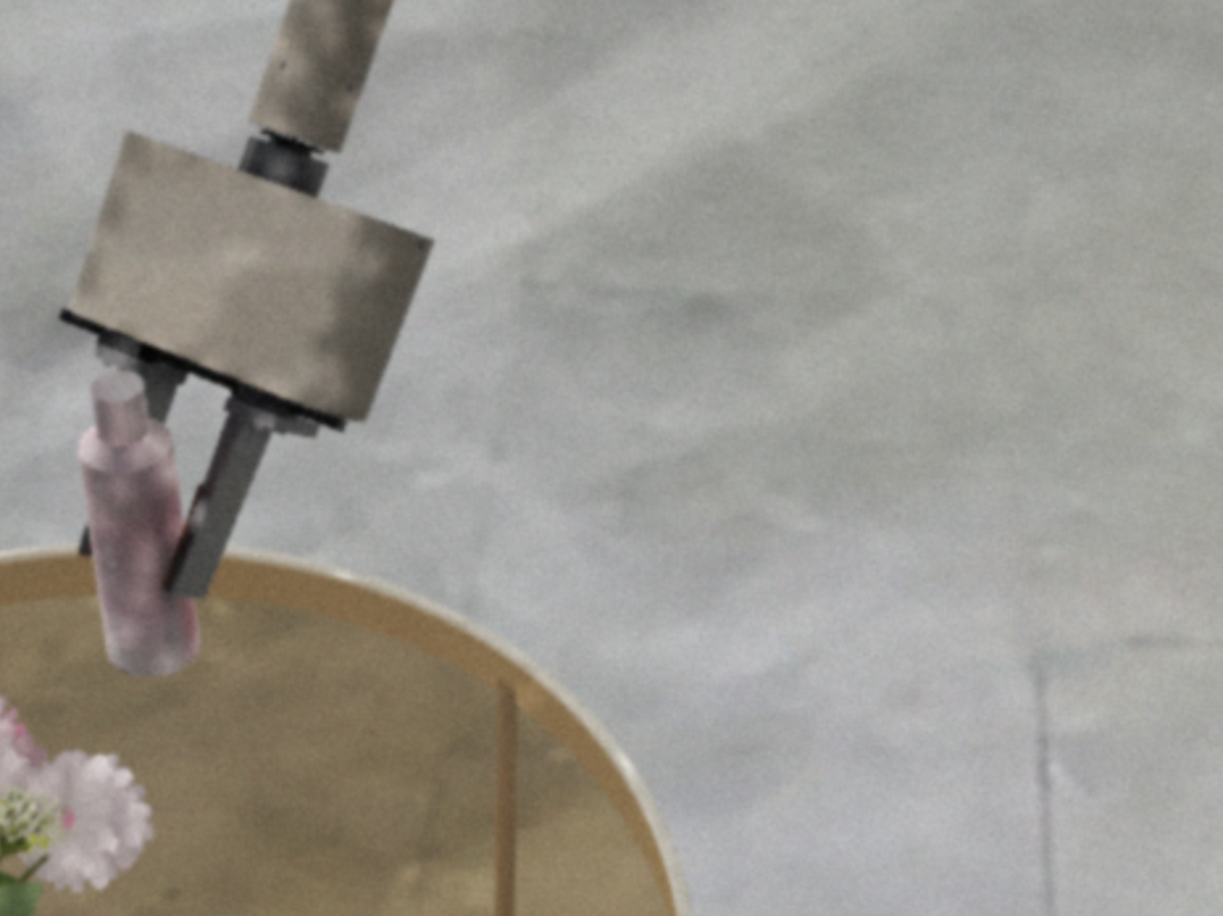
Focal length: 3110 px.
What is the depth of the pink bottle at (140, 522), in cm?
130.9
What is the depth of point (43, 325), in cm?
262.5
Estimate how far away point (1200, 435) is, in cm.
240.9
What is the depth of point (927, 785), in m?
2.13
